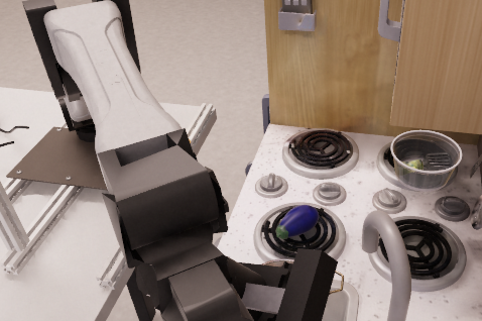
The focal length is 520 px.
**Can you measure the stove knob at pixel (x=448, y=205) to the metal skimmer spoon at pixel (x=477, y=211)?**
5.5 centimetres

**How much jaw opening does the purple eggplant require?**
3.8 centimetres

